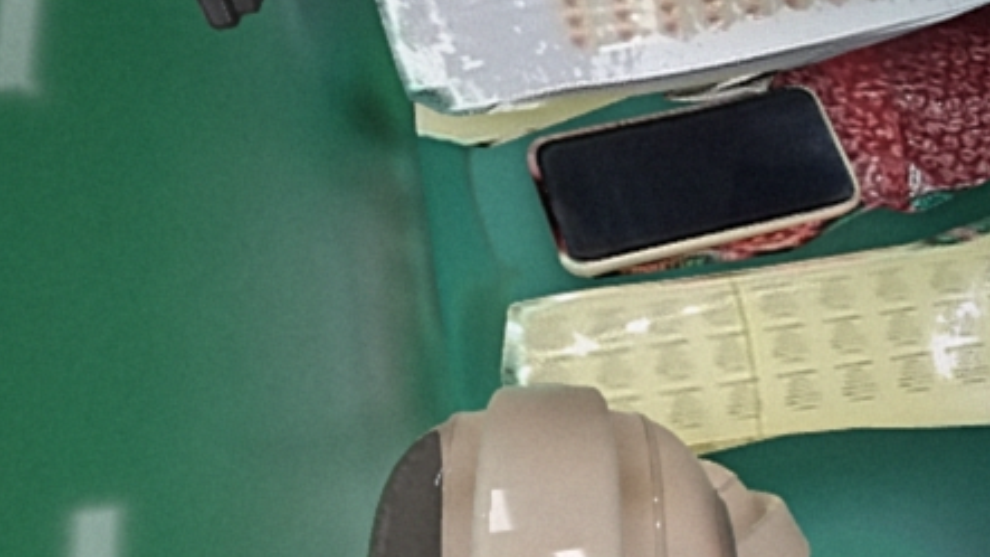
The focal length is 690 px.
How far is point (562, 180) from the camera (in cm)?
37.4
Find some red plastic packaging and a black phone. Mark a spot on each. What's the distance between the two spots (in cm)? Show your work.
Red plastic packaging: at (908, 146), depth: about 39.4 cm
Black phone: at (720, 159), depth: about 37.7 cm
Offset across the image: about 11.2 cm
Depth offset = 39.4 - 37.7 = 1.7 cm
Total distance = sqrt(offset across the image^2 + depth offset^2) = sqrt(11.2^2 + 1.7^2) = 11.3 cm
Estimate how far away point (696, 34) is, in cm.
38.4
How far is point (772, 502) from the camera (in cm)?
25.5
